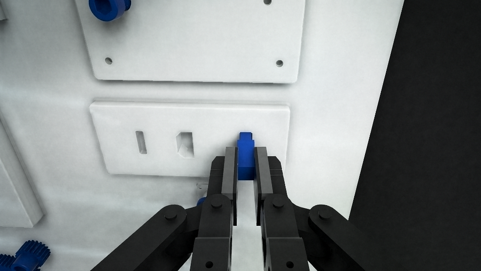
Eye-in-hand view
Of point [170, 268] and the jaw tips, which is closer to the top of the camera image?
The jaw tips are nearer the top of the camera image than point [170, 268].
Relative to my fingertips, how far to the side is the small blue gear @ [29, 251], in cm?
17.3 centimeters left, more or less.
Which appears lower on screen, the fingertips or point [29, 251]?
Point [29, 251] is lower in the picture.
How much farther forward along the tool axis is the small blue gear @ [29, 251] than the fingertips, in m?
Approx. 0.019 meters.
